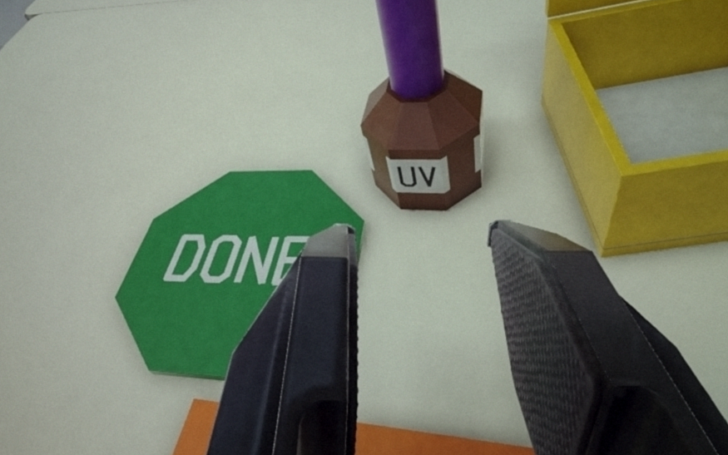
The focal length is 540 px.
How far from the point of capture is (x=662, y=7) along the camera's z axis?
0.204 metres

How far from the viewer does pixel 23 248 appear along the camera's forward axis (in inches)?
9.79

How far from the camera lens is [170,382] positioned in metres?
0.192

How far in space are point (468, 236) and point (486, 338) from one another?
0.139 ft

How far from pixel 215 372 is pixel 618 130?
0.178 meters

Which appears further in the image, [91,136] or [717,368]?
[91,136]

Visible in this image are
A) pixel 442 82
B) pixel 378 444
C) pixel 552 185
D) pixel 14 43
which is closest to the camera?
pixel 378 444

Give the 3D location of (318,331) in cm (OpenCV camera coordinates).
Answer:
(-0.5, 1.2, 6.3)

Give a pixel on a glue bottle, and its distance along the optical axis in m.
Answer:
(398, 141), 0.192 m

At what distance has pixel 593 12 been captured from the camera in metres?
0.207

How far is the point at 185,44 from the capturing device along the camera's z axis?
1.098 ft

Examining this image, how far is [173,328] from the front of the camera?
20.0 centimetres

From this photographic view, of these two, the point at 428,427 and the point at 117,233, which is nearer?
the point at 428,427

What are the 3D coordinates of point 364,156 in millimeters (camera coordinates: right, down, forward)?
(0, -32, 243)

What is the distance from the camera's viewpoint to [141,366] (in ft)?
0.650

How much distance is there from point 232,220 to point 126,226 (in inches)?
2.14

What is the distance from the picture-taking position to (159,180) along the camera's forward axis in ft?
0.854

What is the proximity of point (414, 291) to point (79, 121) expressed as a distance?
0.225m
